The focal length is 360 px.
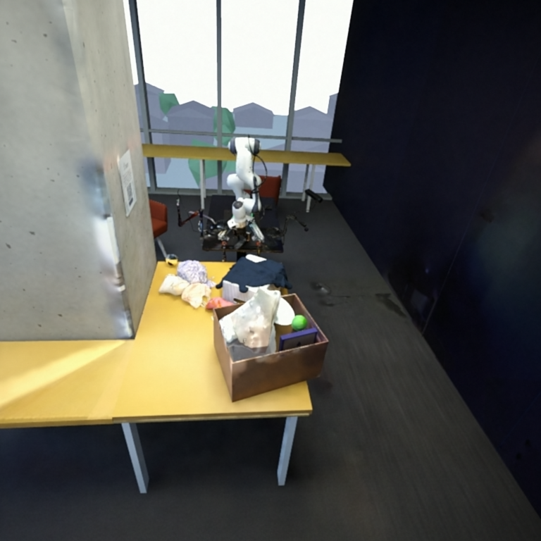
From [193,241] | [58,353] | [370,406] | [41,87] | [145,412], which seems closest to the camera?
[41,87]

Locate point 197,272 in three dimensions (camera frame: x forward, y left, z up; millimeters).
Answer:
(2393, 483, -12)

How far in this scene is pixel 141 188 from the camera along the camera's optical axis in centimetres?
214.4

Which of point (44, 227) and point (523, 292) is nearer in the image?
point (44, 227)

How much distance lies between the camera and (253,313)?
173.4cm

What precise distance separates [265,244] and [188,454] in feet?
4.957

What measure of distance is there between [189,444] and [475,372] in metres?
2.033

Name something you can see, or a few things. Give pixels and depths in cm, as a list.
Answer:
- dark blue shirt (243, 268): 235.3 cm
- peach cloth (191, 297): 229.5 cm
- cream cloth (168, 284): 230.4 cm

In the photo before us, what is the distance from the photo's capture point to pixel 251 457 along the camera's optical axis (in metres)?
2.242

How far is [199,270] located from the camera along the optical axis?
7.919 ft

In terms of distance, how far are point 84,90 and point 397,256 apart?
10.175ft

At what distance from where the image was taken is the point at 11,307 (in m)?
1.803

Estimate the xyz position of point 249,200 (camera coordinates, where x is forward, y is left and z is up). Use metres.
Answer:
(2.511, 0.149, 0.487)

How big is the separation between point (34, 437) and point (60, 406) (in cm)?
90.8

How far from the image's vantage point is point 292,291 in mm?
3667

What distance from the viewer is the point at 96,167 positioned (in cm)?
145.4

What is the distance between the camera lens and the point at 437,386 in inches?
110.46

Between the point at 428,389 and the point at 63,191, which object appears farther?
the point at 428,389
